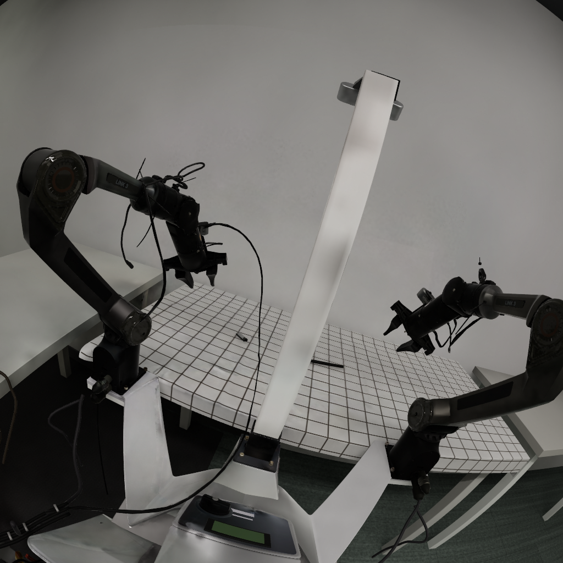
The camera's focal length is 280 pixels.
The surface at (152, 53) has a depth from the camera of 85.2 centimetres.
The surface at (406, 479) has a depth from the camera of 39.3 centimetres.
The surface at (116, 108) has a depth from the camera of 93.7 centimetres.
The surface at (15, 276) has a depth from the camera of 61.8 centimetres.
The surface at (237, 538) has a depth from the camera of 22.9 centimetres.
